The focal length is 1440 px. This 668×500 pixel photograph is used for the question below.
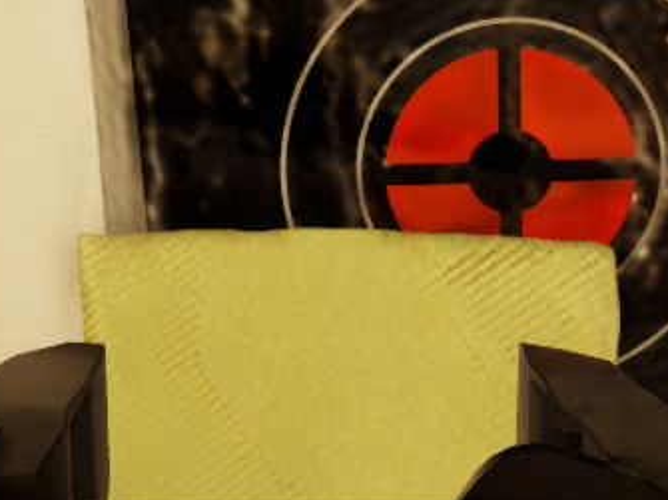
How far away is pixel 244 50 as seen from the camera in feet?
0.916

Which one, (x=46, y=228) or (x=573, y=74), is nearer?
(x=573, y=74)

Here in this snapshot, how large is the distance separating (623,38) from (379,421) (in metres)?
0.091

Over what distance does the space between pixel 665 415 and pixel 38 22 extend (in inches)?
6.70

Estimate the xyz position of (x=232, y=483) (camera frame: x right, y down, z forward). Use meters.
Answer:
(-0.021, 0.049, 0.300)

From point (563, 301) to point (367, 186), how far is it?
45 millimetres

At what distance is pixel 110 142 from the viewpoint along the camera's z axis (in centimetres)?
28.6

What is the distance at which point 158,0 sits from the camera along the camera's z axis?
0.911 ft

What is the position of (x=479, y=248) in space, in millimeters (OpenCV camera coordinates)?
(29, 0, 283)

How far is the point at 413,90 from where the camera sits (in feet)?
0.916

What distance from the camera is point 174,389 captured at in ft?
0.970

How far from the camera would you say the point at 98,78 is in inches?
11.13

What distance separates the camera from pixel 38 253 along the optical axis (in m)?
0.298

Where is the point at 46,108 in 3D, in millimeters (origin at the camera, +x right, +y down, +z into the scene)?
(-58, -29, 289)

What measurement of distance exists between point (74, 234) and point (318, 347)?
55 millimetres

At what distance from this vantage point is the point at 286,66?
0.280 metres

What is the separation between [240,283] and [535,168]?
2.48 inches

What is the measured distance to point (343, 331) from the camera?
0.290 meters

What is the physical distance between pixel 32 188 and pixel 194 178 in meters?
0.034
